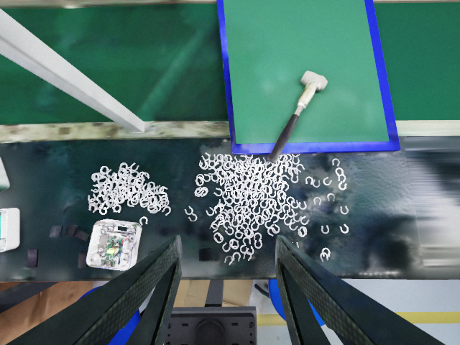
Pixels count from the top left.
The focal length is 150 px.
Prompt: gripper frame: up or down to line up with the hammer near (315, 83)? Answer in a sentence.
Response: To aim directly at the hammer near (315, 83), the end effector must shift, in its own frame, up.

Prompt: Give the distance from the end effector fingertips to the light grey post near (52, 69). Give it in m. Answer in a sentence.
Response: From the fingertips, the distance to the light grey post comes to 0.303 m.

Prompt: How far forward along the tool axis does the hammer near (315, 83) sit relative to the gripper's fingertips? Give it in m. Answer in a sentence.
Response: The approach-axis offset between the TCP and the hammer near (315, 83) is 0.341 m.

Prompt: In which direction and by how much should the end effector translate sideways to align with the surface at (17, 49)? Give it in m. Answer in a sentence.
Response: The lateral move that lines the hand up with the surface at (17, 49) is 0.230 m to the left.

